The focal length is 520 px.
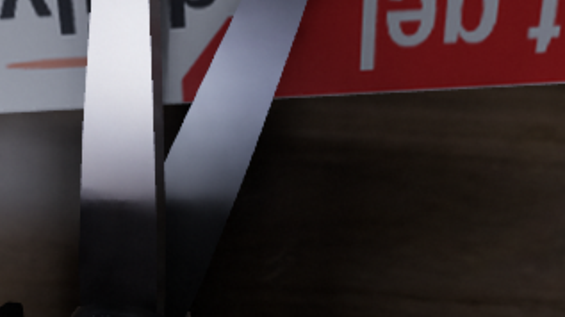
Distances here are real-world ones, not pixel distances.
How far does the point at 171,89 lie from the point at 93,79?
0.012m

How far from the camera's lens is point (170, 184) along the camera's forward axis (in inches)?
3.38

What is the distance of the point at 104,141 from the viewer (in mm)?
80

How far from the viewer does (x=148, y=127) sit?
0.080m

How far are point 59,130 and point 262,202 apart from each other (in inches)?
1.86

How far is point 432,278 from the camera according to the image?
0.423 ft

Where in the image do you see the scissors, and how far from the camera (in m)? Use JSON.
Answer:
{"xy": [147, 214], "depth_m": 0.085}

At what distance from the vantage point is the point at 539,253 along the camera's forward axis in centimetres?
13.2

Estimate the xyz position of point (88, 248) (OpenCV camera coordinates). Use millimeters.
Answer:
(-34, 16, 86)

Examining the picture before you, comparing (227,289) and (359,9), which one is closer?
(359,9)

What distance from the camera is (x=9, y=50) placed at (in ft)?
0.250

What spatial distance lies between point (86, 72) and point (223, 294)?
6.4 centimetres

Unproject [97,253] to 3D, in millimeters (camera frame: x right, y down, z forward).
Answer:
(-33, 17, 87)

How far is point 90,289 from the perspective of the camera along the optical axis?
89mm

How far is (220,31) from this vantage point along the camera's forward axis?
82mm

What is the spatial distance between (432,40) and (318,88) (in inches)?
0.72

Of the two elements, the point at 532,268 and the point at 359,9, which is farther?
the point at 532,268
